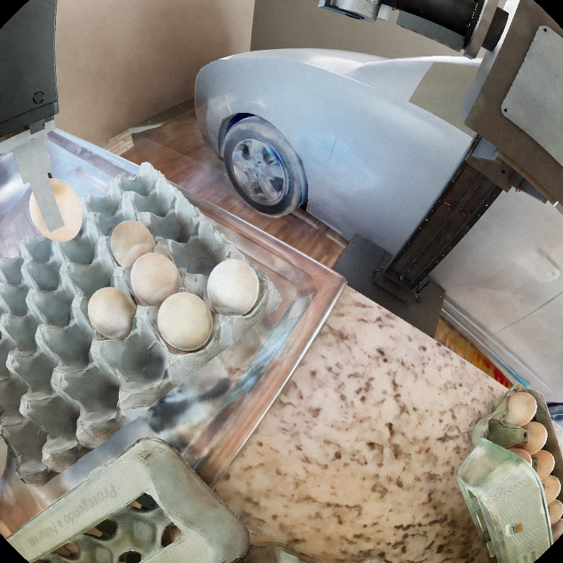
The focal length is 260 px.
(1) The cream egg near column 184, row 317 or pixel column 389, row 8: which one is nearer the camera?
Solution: cream egg near column 184, row 317
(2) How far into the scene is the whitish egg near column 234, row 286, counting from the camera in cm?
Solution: 19.0
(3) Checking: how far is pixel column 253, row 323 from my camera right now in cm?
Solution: 21.0
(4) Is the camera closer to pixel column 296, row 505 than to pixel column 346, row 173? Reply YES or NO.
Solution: YES
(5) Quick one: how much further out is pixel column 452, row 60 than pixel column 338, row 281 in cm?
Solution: 27.6
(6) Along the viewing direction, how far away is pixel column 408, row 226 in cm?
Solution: 95.7
